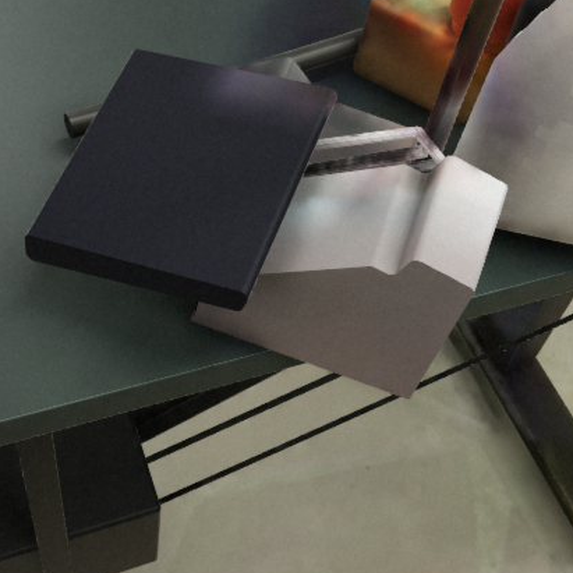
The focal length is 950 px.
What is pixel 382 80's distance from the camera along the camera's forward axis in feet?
1.586

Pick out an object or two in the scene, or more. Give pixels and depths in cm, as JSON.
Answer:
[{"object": "pale angular block", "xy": [357, 294], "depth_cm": 33.8}]

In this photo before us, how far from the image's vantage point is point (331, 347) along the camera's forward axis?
373 millimetres

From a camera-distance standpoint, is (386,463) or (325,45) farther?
(386,463)

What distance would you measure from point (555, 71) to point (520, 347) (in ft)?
2.968

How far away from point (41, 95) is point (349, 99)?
0.495 feet

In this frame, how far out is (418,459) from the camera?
1265mm

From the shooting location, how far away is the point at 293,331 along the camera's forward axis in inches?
14.64

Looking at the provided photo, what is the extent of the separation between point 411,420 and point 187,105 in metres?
0.990

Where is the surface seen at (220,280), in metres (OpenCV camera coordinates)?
(-0.022, -0.002, 0.326)

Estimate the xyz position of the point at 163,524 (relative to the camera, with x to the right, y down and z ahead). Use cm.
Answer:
(-14.9, 28.9, 117.1)

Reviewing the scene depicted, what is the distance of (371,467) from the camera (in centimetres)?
124.9

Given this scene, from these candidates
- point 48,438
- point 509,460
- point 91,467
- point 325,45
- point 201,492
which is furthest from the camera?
point 509,460

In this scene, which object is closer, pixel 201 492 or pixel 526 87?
pixel 526 87

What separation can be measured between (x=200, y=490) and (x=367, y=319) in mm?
897

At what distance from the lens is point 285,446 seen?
733mm

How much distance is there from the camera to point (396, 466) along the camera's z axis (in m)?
1.255

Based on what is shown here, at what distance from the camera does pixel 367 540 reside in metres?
1.191
